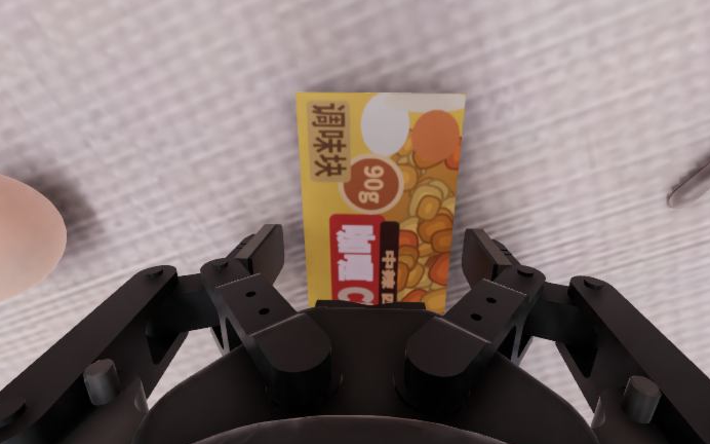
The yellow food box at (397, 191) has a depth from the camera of 14 centimeters.
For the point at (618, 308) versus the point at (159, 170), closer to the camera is the point at (618, 308).
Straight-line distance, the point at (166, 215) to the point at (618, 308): 20 centimeters.
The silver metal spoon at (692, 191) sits 14 centimeters from the camera.
